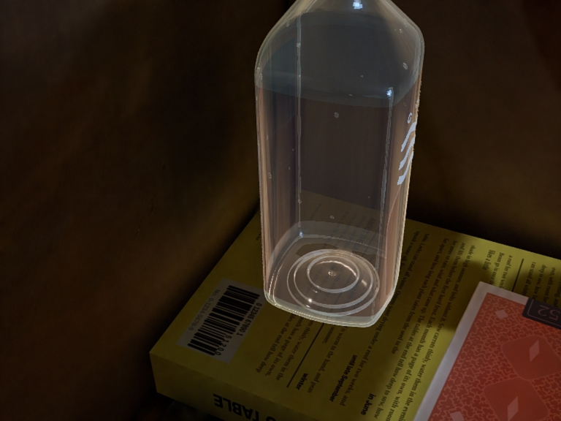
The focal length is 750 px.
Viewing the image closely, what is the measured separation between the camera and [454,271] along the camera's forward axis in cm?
37.7

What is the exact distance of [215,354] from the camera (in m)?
0.341

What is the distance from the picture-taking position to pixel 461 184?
39.6 cm

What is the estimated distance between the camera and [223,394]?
334mm

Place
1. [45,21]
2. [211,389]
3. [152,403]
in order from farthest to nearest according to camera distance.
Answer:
[152,403] > [211,389] > [45,21]

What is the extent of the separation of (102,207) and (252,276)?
0.100m

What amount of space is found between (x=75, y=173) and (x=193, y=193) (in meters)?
0.087

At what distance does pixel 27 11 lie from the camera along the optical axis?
23.8cm

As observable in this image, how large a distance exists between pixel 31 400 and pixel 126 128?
0.114 metres

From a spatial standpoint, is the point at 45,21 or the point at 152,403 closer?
the point at 45,21

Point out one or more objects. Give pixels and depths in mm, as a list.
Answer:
- bottle (354, 126): 276 mm

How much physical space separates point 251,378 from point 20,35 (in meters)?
0.173

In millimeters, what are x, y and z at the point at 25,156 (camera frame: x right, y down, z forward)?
(-87, -19, 256)

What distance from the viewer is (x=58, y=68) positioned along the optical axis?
0.258 m

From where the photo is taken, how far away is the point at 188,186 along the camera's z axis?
35.7 centimetres

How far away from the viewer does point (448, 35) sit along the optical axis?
349mm

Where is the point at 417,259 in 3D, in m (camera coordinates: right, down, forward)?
(0.070, 0.025, 0.384)

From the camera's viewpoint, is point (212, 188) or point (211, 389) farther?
point (212, 188)
